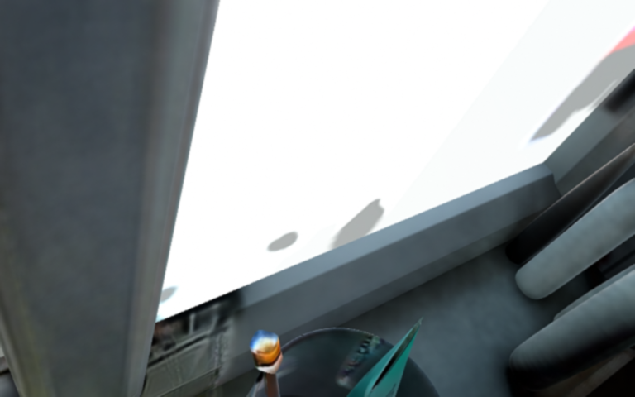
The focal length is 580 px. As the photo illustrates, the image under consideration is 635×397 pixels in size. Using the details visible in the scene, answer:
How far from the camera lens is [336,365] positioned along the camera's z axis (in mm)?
380

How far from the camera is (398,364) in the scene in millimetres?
292

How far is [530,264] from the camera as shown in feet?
1.807

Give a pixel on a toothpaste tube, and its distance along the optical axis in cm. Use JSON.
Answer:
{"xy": [387, 377], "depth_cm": 28.5}

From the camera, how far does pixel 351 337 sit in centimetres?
34.2

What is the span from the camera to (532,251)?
1.856 ft

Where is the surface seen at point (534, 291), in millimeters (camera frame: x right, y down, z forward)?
(208, 89, 552)

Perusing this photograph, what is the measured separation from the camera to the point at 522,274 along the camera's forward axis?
1.832ft

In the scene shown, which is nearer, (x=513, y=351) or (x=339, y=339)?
(x=339, y=339)

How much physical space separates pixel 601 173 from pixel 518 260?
138mm

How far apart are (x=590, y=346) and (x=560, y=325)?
29 millimetres

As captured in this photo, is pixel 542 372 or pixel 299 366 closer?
pixel 299 366

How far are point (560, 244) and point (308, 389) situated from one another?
10.23 inches

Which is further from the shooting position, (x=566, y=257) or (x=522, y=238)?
(x=522, y=238)

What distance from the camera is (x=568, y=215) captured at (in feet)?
1.695

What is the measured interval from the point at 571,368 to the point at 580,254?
0.326 ft

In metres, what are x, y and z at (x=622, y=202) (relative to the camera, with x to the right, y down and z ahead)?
(0.240, 0.003, 0.453)

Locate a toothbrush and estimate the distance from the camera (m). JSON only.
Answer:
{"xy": [269, 355], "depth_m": 0.270}

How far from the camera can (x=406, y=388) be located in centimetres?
35.3
